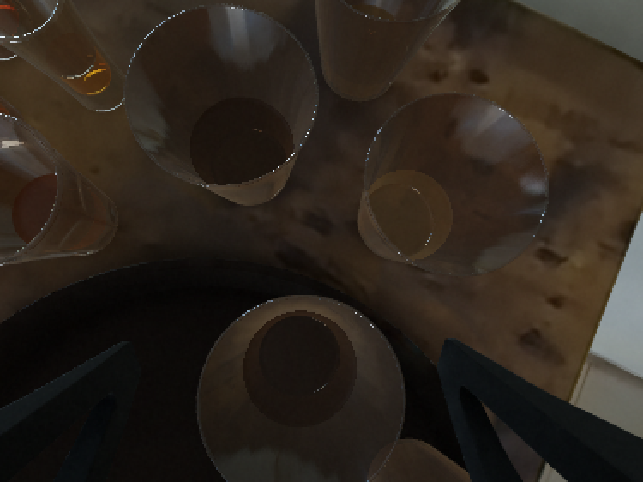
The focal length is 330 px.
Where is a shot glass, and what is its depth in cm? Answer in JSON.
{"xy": [28, 24], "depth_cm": 17.2}
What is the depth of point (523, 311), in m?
0.219
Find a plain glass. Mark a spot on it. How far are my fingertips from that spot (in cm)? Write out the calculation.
Where the fingertips would meet: at (291, 357), depth ≈ 10.9 cm
Plain glass: at (300, 367), depth ≈ 17.1 cm
Ahead = object depth - fingertip depth = 17.1 - 10.9 = 6.2 cm
Right of the fingertips ≈ 0.1 cm
Down from the fingertips ≈ 2.5 cm
Straight-line distance = √(ahead² + right² + down²) = √(6.2² + 0.1² + 2.5²) = 6.7 cm
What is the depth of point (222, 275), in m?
0.193
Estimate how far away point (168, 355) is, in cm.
20.2
